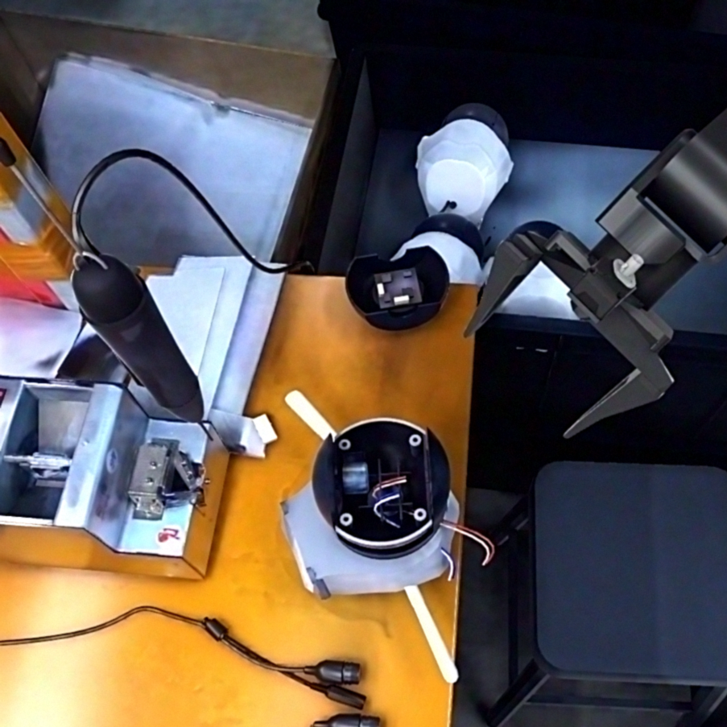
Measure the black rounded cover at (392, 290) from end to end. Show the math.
Real size ≈ 10.2 cm
Endpoints: (348, 298), (449, 282)
Size in pixels = √((449 - 348)² + (298 - 282)²) = 102 px
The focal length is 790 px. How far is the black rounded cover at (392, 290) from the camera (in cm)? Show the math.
Distance from the camera = focal length · real size / size in pixels = 790 · 10.2 / 102 = 79.0 cm
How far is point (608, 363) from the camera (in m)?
1.02
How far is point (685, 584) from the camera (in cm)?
99.6
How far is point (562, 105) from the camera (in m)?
1.18
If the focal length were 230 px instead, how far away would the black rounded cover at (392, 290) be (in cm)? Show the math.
Distance from the camera = focal length · real size / size in pixels = 230 · 10.2 / 102 = 23.0 cm
